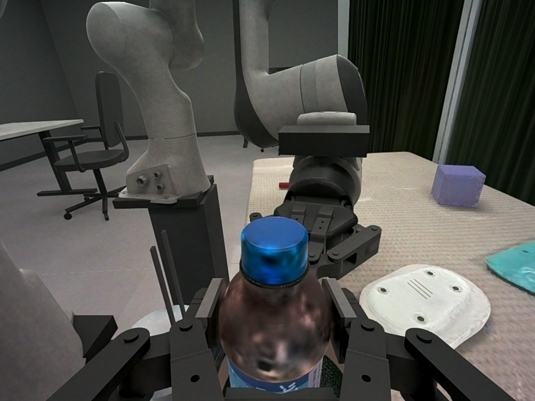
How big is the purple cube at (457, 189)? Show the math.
Actual size ≈ 9.3 cm
Endpoints: (456, 206), (460, 165)
Size in the image = √((460 − 456)² + (206 − 165)²) = 41 px
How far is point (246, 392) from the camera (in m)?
0.07
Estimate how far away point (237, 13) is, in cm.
34.1
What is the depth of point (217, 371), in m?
0.15
